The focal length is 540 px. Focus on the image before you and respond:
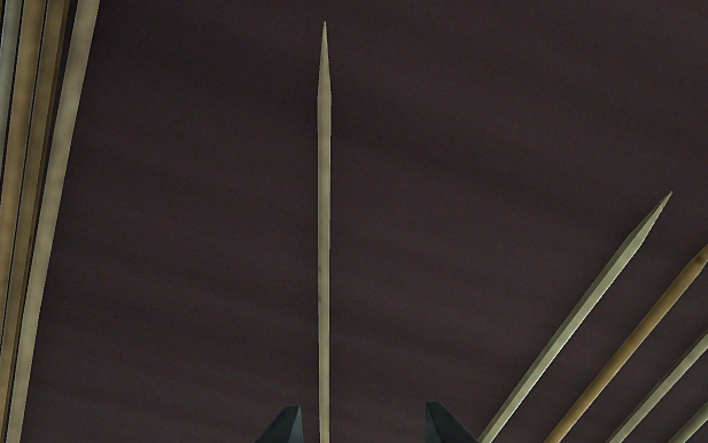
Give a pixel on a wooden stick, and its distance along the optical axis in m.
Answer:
[32,184], 0.130 m

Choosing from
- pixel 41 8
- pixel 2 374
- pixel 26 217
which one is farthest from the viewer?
pixel 2 374

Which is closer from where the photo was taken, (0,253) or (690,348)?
(0,253)

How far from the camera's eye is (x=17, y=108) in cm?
12.1

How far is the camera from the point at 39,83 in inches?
4.65

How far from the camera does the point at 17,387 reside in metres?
0.162

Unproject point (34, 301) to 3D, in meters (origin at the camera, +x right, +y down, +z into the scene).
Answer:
(-0.087, 0.022, 0.147)

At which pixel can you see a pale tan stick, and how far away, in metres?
(324, 96), 0.122 metres

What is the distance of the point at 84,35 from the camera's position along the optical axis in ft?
0.372

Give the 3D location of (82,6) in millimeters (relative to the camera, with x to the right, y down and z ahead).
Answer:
(-55, -44, 111)

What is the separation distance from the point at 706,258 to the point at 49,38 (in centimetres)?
17.0

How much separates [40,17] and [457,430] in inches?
4.56

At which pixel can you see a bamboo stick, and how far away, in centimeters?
(29, 324), 15.1 centimeters

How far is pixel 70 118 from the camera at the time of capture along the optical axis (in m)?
0.123

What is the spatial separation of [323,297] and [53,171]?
0.243 feet

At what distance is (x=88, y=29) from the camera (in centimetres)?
11.3

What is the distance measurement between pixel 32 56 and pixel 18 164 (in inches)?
1.07

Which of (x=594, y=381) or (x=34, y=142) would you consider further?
(x=594, y=381)

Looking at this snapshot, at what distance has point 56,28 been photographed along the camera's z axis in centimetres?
11.3

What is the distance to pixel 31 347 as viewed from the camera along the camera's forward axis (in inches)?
6.15
